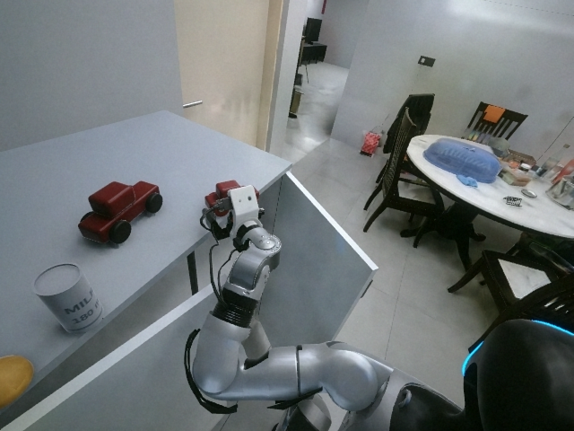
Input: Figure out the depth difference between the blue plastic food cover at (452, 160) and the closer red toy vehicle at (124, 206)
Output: roughly 1315 mm
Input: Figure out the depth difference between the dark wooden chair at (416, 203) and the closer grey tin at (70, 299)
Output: roughly 1693 mm
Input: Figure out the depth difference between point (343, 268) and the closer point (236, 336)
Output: roughly 299 mm
